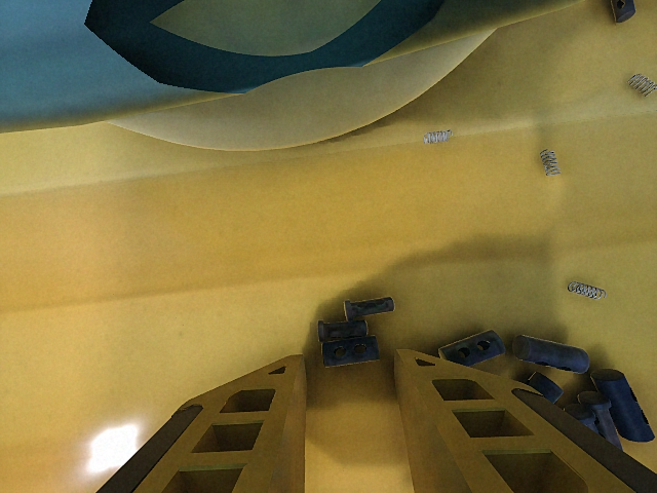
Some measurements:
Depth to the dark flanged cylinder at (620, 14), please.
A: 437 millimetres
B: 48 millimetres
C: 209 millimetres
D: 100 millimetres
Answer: D: 100 millimetres
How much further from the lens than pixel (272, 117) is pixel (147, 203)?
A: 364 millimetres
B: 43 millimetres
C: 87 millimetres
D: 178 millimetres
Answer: B: 43 millimetres
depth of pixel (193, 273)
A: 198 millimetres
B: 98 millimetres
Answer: B: 98 millimetres
